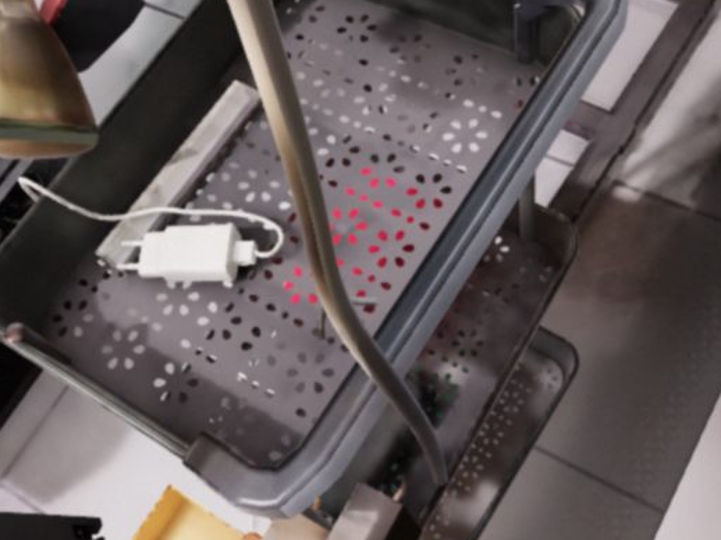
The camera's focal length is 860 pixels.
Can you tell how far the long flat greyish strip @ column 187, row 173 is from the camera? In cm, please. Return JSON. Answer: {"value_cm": 62.0}
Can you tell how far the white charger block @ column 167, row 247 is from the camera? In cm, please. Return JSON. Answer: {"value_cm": 57.9}
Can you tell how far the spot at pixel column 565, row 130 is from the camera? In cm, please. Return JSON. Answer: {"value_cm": 127.8}
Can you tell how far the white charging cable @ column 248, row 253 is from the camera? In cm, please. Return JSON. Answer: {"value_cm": 57.1}
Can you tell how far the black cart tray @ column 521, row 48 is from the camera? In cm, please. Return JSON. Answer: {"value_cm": 60.1}
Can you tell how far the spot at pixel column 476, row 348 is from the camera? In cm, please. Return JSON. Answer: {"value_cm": 82.5}
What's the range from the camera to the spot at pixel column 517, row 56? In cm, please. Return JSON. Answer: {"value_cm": 61.4}
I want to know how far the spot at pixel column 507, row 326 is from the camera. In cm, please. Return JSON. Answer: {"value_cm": 82.9}
